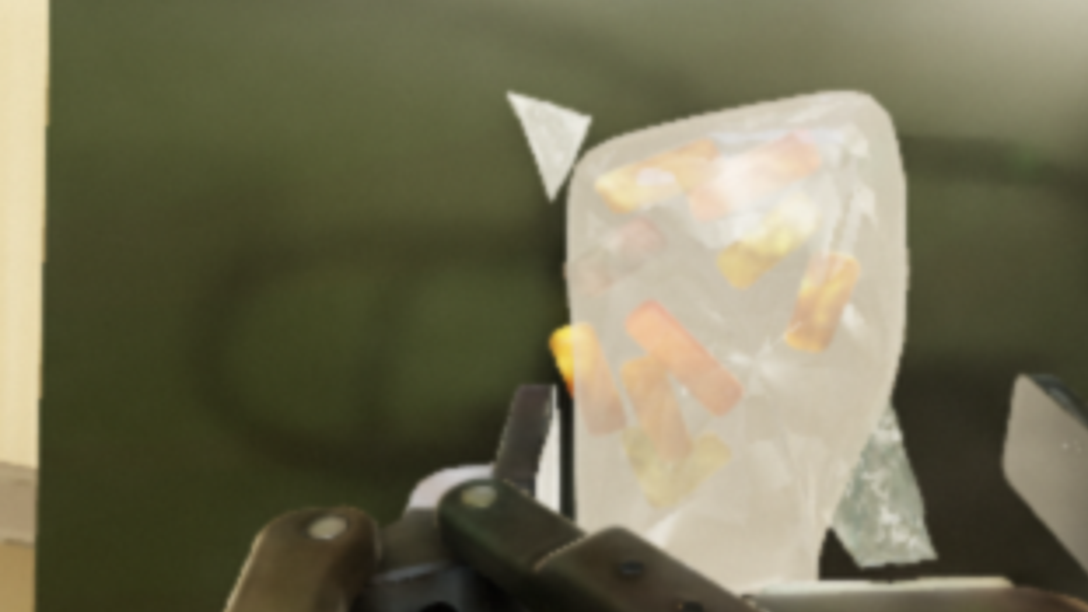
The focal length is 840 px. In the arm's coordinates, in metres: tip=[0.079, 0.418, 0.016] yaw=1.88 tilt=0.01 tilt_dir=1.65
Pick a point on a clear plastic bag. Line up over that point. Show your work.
Clear plastic bag: at (746, 344)
Where the gripper would land: (748, 348)
Gap right in the picture ≈ 0.000 m
Gap up in the picture ≈ 0.001 m
Picture right, in the arm's axes = (cos(yaw), sin(yaw)) = (cos(1.88), sin(1.88)) = (-0.304, 0.953)
Picture up, in the arm's axes = (-sin(yaw), cos(yaw)) = (-0.953, -0.304)
Move = gap right * picture right + gap up * picture up = 0.000 * (-0.304, 0.953) + 0.001 * (-0.953, -0.304) = (-0.001, 0.000) m
Target = tip + move = (0.079, 0.418) + (-0.001, 0.000) = (0.078, 0.418) m
Distance to move = sqrt((-0.001)^2 + 0.000^2) = 0.001 m
Already lined up (within 0.02 m)? 0.001 < 0.02, so yes
